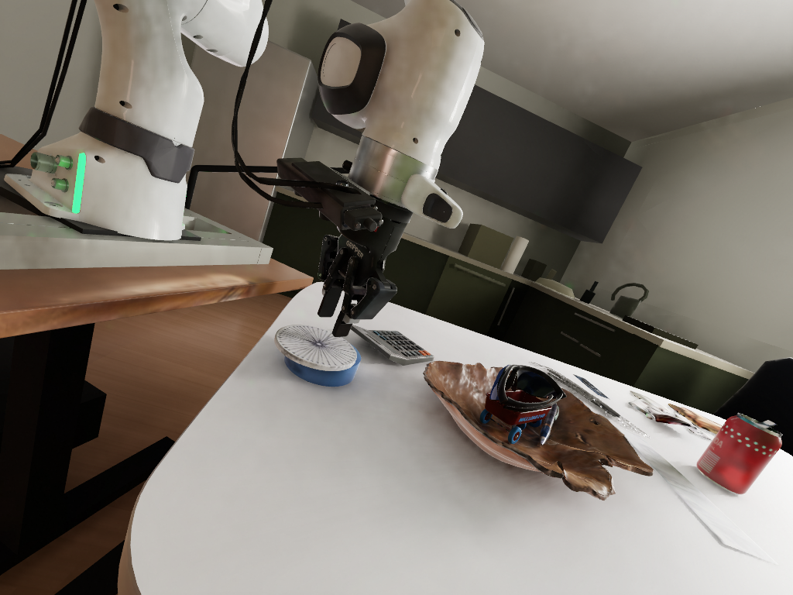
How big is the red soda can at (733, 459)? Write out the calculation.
Real span ~ 13.0 cm
Opposite edges: (715, 484), (762, 422)
Span in pixels = sqrt((762 - 715)**2 + (484 - 422)**2) = 78 px
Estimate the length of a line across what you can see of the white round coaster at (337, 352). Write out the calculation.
Real span ~ 9.9 cm
Opposite edges: (275, 334), (355, 361)
Span in pixels = sqrt((355 - 275)**2 + (361 - 334)**2) = 84 px
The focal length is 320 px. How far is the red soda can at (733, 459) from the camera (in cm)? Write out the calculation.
Distance = focal length * real span / span in pixels = 320 * 13.0 / 78 = 53.3 cm
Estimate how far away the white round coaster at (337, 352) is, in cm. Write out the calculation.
Distance = focal length * real span / span in pixels = 320 * 9.9 / 84 = 37.7 cm
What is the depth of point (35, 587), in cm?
65.0
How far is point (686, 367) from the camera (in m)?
1.617
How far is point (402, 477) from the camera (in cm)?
28.8
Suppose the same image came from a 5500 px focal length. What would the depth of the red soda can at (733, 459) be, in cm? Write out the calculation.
Distance = focal length * real span / span in pixels = 5500 * 13.0 / 78 = 916.7 cm
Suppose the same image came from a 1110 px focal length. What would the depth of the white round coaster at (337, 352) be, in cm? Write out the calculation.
Distance = focal length * real span / span in pixels = 1110 * 9.9 / 84 = 130.8 cm
